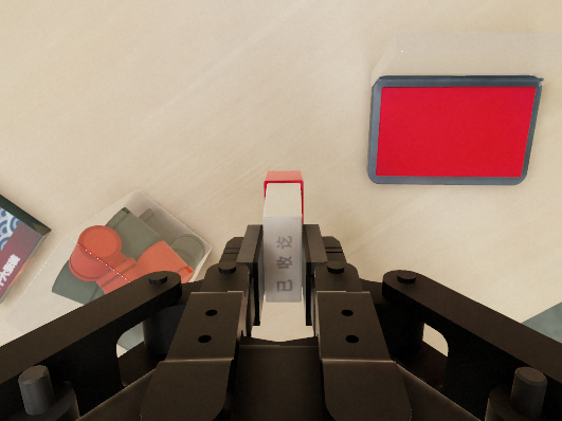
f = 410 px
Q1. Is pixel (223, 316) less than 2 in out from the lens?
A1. no

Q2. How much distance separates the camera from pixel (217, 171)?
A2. 13.6 in

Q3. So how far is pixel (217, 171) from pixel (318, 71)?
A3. 4.6 in

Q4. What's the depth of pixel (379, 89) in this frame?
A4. 12.3 in

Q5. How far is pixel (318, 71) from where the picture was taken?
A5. 12.6 in

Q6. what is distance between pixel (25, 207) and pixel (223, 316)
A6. 14.0 in

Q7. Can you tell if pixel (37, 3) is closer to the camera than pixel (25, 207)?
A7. yes

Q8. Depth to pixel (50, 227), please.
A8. 14.5 in

